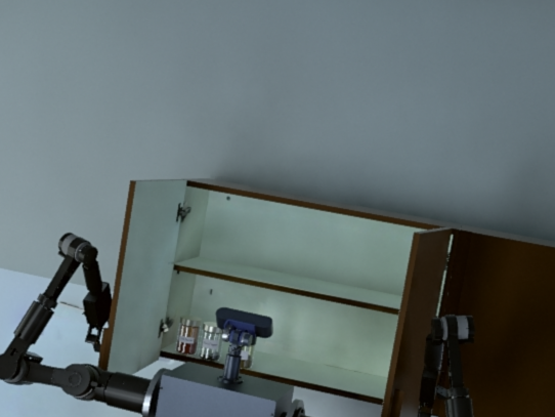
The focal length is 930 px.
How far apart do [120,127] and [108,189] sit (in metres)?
0.230

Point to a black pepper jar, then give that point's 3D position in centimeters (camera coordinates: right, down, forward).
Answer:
(215, 347), at (-20.3, 45.8, 306.4)

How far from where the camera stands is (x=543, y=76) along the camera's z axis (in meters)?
3.061

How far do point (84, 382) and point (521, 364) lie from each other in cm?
130.6

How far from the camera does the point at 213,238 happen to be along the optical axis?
3332mm

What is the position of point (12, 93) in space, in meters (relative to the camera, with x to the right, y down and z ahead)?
(-0.985, -0.427, 3.529)

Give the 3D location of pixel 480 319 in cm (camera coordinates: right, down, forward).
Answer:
(62.6, 34.1, 283.7)

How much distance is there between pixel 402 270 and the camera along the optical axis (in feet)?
10.452

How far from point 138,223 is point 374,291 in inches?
36.14

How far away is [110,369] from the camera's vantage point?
2.675 m

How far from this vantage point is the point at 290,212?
3.266m

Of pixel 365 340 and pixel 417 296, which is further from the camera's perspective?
pixel 365 340

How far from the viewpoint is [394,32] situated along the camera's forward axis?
10.419 feet

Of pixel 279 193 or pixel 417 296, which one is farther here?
pixel 279 193

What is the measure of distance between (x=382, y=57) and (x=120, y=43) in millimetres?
960

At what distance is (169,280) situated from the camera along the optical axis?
3055 mm

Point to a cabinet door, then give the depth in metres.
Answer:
(139, 300), 2.815 metres

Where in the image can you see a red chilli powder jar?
(186,344)

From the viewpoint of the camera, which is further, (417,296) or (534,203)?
(534,203)

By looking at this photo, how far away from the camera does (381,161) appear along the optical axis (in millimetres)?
3202
